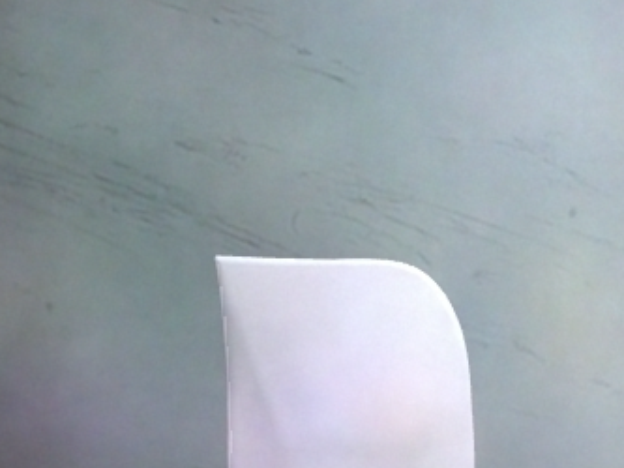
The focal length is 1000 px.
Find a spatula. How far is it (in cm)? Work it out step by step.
Location: (356, 379)
Edge pixels: (227, 440), (471, 428)
Size in pixels = sqrt((471 - 227)**2 + (440 - 428)**2) = 244 px
Real size ~ 3.9 cm
Distance = focal length * real size / size in pixels = 1000 * 3.9 / 244 = 16.0 cm
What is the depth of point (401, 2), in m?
0.684
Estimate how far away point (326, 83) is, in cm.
69.6
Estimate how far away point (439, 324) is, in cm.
15.8
